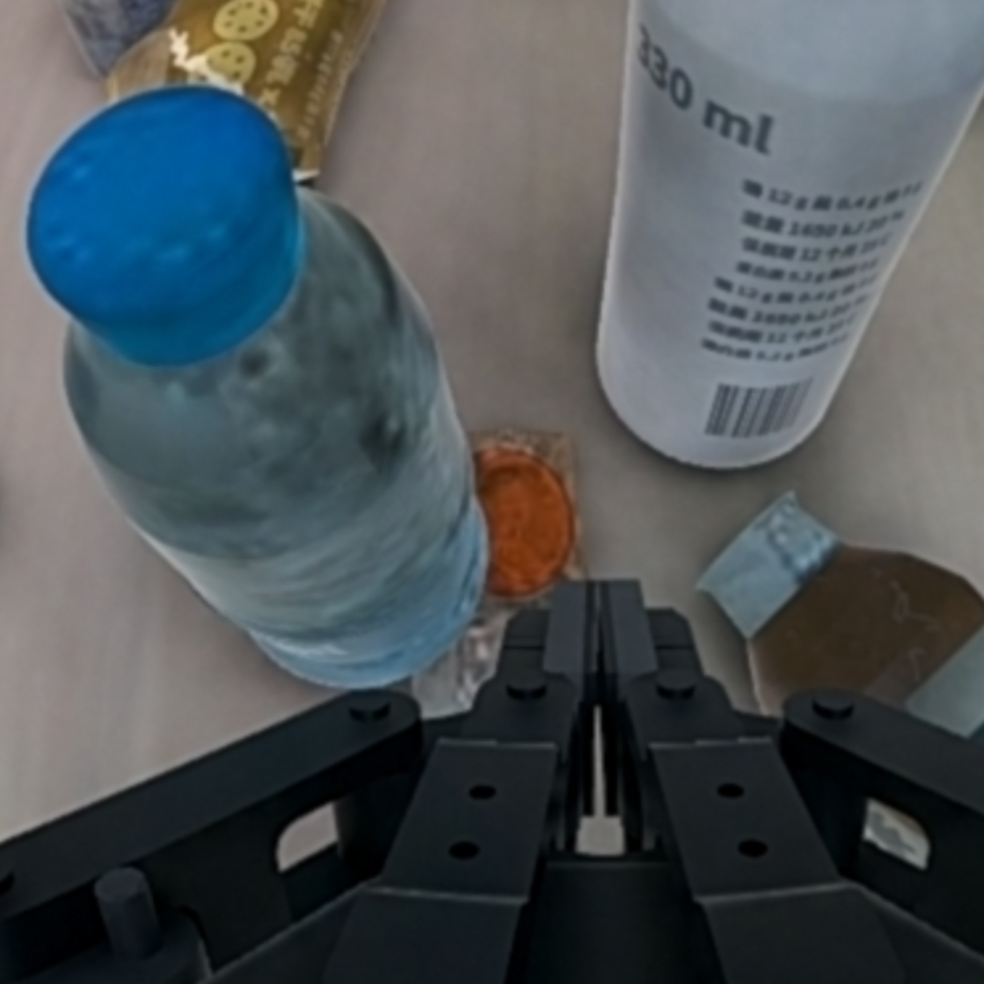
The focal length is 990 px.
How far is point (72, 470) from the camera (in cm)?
26.3
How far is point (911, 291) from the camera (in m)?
0.30
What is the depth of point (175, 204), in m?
0.11
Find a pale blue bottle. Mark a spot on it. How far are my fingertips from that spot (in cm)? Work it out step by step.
Where the fingertips would meet: pixel (597, 652), depth ≈ 15.5 cm
Pale blue bottle: pixel (236, 486), depth ≈ 13.2 cm
Forward = object depth - fingertip depth = 13.2 - 15.5 = -2.3 cm
Right of the fingertips ≈ -5.0 cm
Down from the fingertips ≈ -2.6 cm
Straight-line distance = sqrt(forward^2 + right^2 + down^2) = sqrt((-2.3)^2 + (-5.0)^2 + (-2.6)^2) = 6.1 cm
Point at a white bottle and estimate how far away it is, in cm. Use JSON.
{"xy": [729, 204], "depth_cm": 16.5}
